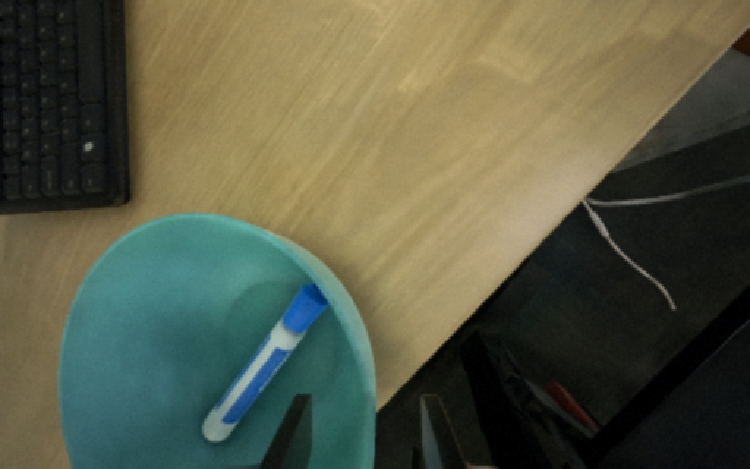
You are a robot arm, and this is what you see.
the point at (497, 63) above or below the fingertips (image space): above
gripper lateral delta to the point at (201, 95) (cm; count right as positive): -13.2
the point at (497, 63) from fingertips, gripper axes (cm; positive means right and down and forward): 7.5, -17.1, 5.2
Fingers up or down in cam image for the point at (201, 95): up
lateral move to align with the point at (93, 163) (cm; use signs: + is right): -22.1
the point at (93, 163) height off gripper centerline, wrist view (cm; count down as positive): -12.8
